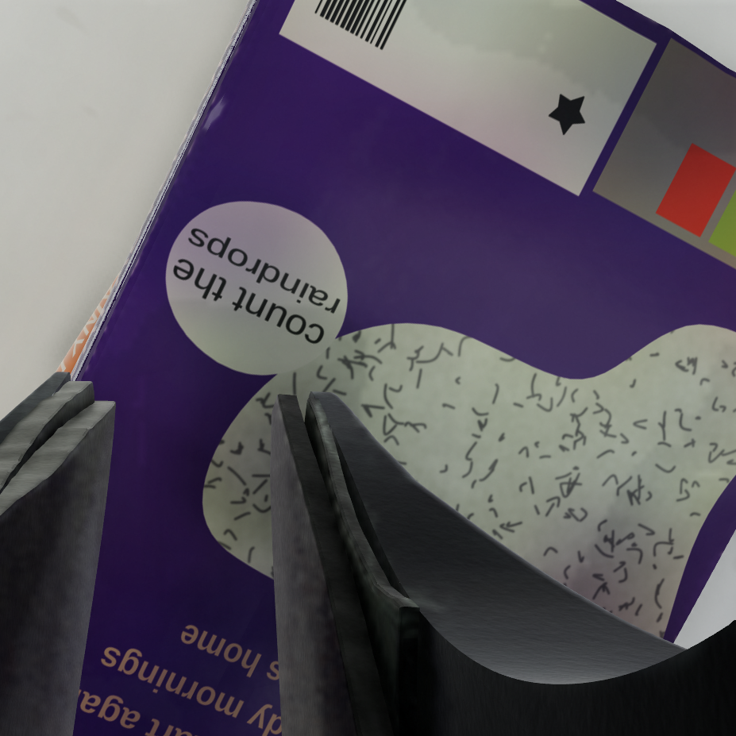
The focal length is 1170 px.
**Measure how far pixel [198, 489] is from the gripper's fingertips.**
Approximately 74 mm.

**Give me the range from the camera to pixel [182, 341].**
208 mm, roughly.

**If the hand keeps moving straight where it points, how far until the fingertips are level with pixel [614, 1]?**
Roughly 92 mm ahead of the tips.

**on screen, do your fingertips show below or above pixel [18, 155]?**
The fingertips appear below pixel [18, 155] in the photo.

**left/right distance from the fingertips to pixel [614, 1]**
68 mm right, more or less.

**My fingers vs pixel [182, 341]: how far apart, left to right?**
That's 7 mm left.

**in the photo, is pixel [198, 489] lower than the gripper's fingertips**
Yes.

